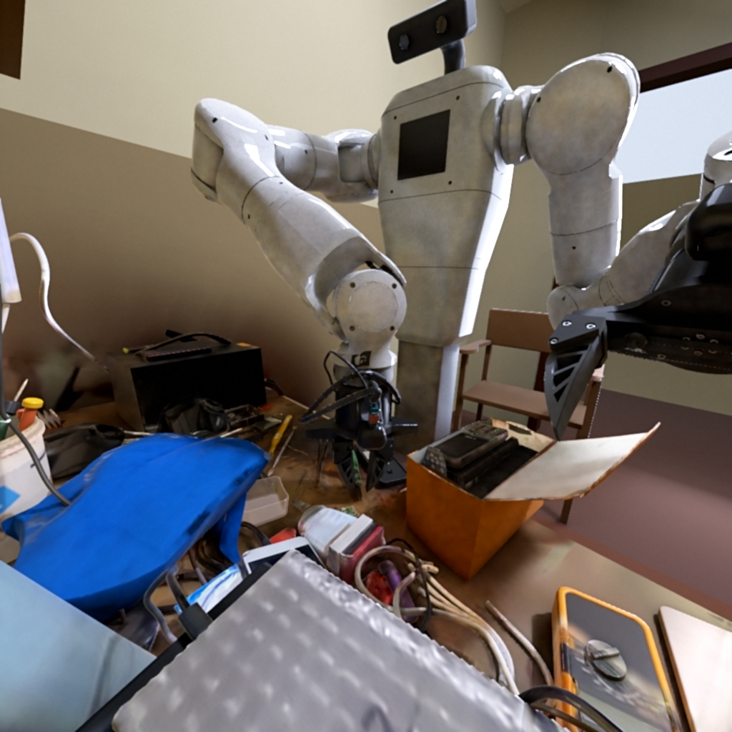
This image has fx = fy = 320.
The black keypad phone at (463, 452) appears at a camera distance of 39 cm.
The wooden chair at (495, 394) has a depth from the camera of 168 cm.
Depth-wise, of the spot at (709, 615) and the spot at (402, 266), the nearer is the spot at (709, 615).
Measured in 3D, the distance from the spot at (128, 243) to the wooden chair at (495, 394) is 163 cm.
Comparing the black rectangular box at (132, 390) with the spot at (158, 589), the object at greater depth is the black rectangular box at (132, 390).
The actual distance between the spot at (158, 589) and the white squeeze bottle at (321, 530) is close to 17 cm.
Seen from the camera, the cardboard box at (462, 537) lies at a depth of 33 cm.
